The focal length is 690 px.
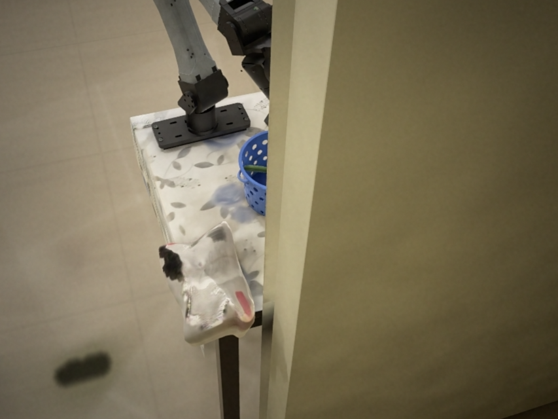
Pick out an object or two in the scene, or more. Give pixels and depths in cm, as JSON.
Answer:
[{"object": "plastic bag", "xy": [199, 287], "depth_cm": 114.3}]

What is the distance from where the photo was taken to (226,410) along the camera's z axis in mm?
1577

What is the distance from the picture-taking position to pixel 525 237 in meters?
1.034

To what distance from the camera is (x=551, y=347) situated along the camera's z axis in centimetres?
150.7

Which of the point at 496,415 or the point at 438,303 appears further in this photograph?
the point at 496,415

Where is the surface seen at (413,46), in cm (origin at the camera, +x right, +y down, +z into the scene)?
(12.5, -15.2, 64.1)

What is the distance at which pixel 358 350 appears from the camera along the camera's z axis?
1176 millimetres

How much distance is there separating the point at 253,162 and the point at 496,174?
596 mm

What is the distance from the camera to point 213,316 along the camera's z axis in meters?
1.115

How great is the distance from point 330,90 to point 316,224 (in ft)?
0.716

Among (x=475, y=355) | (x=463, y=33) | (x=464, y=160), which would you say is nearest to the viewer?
(x=463, y=33)

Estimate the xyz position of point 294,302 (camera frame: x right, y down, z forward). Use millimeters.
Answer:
(23, 134, 1000)

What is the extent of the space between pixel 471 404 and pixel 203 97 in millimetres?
982

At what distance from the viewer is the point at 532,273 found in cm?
115.2

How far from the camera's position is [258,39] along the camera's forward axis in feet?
3.718

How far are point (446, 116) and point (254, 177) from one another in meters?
0.684

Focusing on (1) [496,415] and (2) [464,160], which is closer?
(2) [464,160]

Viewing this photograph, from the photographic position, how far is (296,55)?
0.722 meters
